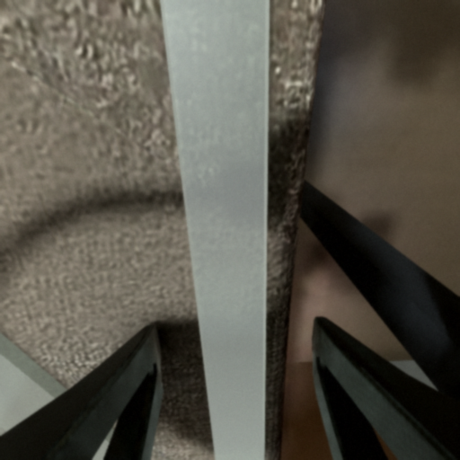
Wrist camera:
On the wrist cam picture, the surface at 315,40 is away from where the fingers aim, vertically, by 86 millimetres up.
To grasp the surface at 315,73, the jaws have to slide right.
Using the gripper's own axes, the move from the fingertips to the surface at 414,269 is 177 millimetres to the right, 64 millimetres down and 142 millimetres forward.
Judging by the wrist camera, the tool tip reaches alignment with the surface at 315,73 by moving up.
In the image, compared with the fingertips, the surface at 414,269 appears higher.
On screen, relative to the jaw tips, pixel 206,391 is lower.
